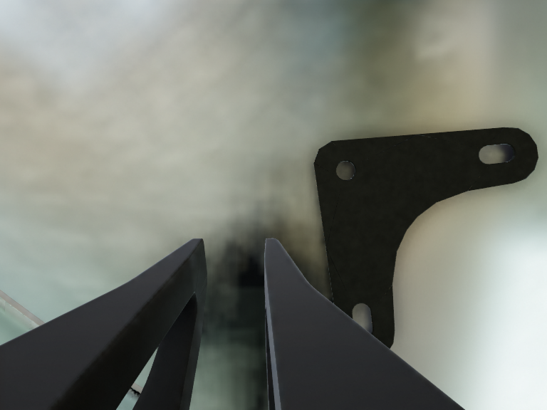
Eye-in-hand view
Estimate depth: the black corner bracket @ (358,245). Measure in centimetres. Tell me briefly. Estimated at 13.3 centimetres.
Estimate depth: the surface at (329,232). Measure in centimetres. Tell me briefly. Estimated at 13.4 centimetres.
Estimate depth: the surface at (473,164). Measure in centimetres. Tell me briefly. Estimated at 13.3 centimetres.
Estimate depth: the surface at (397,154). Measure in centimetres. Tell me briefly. Estimated at 13.3 centimetres.
